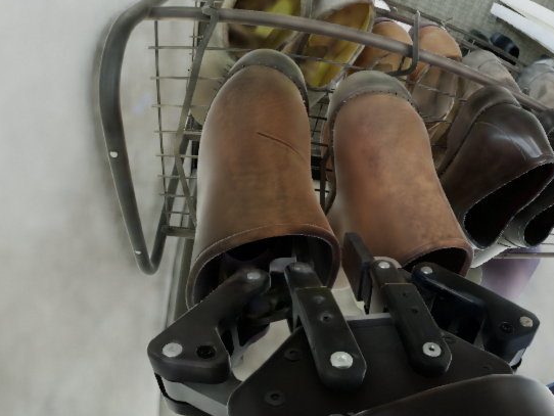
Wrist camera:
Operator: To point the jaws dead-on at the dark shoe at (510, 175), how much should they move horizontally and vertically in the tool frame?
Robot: 17.5 cm to the right; 3.7 cm up
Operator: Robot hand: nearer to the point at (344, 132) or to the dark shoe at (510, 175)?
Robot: the point at (344, 132)
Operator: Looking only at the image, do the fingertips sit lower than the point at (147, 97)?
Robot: yes
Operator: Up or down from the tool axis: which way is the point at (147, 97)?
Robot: up
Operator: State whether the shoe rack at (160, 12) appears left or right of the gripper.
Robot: left
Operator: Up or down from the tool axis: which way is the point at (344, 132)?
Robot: up
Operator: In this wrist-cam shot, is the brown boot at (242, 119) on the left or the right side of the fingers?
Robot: left
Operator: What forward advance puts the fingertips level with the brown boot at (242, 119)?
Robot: 1.7 cm
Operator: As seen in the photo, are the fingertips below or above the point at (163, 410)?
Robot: above
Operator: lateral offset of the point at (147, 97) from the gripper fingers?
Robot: 16.3 cm to the left
